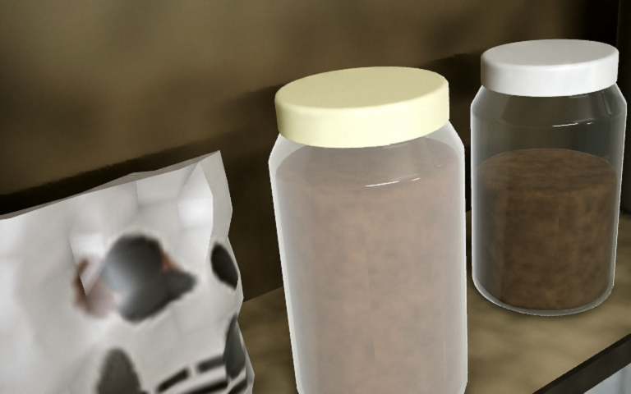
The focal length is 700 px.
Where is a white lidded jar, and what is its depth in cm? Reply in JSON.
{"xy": [550, 218], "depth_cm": 33.3}
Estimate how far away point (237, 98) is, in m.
0.364
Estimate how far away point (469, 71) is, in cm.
45.3
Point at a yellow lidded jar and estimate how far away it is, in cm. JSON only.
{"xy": [332, 164], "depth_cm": 24.8}
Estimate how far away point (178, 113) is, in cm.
34.8
